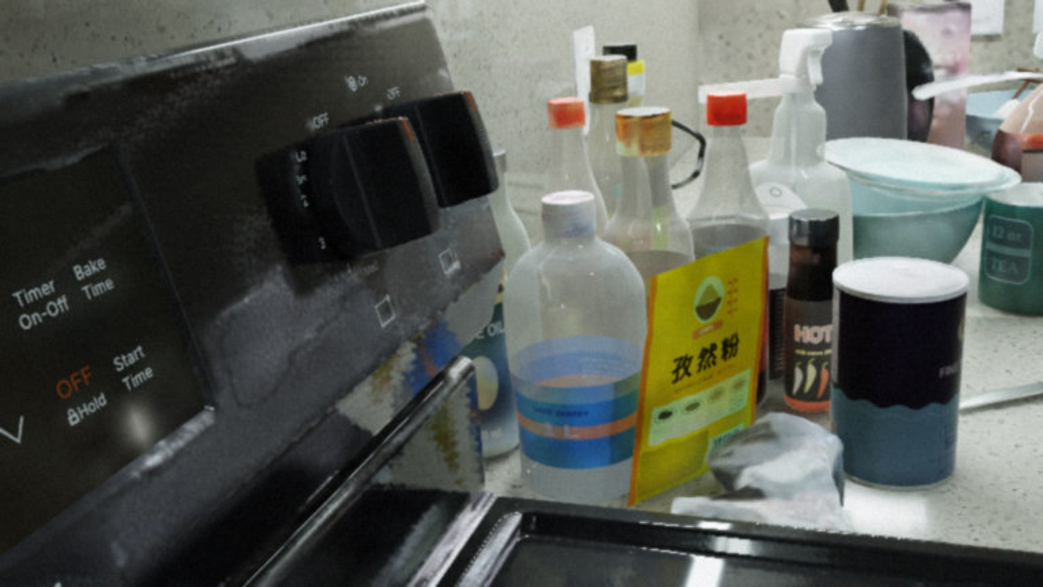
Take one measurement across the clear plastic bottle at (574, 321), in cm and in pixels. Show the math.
Real size ~ 20.8 cm
Edge pixels: (569, 191), (583, 502)
Apparent size = sqrt((583 - 569)**2 + (502 - 191)**2) = 311 px
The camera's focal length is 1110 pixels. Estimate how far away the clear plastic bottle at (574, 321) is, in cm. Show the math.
Depth = focal length * real size / apparent size = 1110 * 20.8 / 311 = 74.2 cm
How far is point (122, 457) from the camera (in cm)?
32.4
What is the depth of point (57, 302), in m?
0.312
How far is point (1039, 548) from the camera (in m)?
0.663
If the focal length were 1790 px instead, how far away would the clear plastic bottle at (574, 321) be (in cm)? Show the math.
Depth = focal length * real size / apparent size = 1790 * 20.8 / 311 = 119.7 cm
